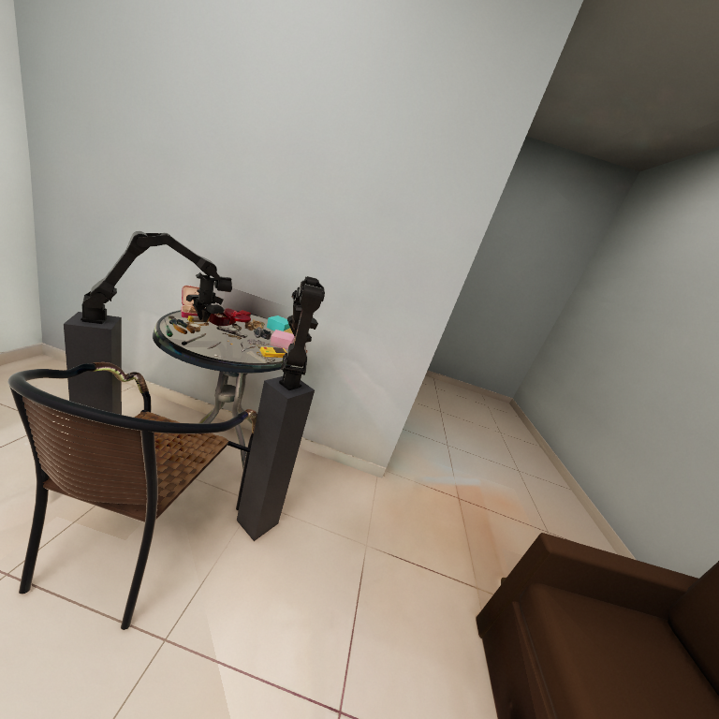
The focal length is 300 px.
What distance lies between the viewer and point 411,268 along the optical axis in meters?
1.57

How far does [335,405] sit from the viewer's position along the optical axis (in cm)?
189.4

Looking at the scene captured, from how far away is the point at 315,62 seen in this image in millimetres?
1350

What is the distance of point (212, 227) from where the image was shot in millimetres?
1673

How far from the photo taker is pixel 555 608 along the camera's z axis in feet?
3.44

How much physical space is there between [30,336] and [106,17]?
1.88 meters

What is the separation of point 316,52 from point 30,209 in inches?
74.70

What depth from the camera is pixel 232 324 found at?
5.066 ft

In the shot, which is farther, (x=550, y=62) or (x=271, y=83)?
(x=271, y=83)

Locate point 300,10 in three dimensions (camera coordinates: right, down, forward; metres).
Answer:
(-0.257, -1.505, 1.300)

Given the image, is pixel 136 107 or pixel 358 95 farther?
pixel 136 107

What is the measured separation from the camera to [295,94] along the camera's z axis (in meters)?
1.40

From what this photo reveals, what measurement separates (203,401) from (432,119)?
6.751ft

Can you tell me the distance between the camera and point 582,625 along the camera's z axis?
1.02 meters

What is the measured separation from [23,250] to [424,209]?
2395mm

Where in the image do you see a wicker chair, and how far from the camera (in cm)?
[101,476], 82.9 cm

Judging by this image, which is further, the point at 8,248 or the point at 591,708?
the point at 8,248

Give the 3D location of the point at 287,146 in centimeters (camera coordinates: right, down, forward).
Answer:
(-35.2, -104.6, 148.0)
